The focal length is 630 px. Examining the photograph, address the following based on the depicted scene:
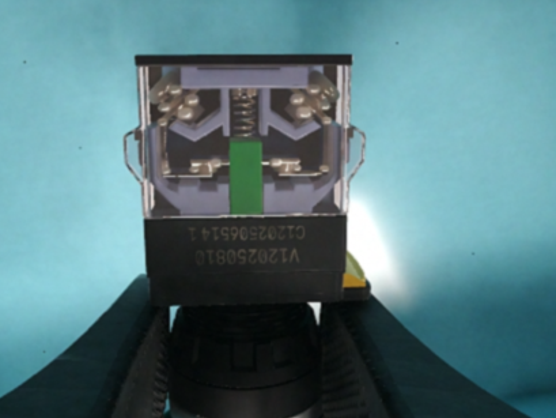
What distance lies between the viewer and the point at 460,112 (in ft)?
0.55

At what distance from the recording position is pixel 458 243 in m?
0.18

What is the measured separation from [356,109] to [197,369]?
0.09 meters

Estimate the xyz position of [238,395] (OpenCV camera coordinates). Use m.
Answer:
(-0.006, 0.030, 0.102)

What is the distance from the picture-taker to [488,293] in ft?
0.62

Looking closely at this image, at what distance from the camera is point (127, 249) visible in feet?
0.60

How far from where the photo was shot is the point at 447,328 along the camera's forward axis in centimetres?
19.3

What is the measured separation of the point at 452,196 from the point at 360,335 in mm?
95

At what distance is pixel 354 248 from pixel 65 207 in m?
0.08

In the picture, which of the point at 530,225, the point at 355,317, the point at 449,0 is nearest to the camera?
the point at 355,317

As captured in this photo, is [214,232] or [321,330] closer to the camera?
[214,232]

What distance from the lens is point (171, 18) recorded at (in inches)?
6.24

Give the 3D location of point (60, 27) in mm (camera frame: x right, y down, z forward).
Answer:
(-56, -46, 160)

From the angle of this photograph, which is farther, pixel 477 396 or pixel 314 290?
pixel 314 290

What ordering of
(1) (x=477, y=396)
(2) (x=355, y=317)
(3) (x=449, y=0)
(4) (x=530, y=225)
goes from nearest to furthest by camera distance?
(1) (x=477, y=396), (2) (x=355, y=317), (3) (x=449, y=0), (4) (x=530, y=225)

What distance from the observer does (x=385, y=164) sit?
17.3 centimetres

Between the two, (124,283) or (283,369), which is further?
(124,283)

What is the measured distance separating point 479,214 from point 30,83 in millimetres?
128

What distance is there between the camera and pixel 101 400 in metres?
0.07

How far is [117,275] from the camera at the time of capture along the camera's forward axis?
18.7 cm

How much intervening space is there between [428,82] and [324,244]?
8.4cm

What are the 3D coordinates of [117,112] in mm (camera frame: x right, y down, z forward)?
(-43, -26, 168)

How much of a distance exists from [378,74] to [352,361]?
0.301 ft
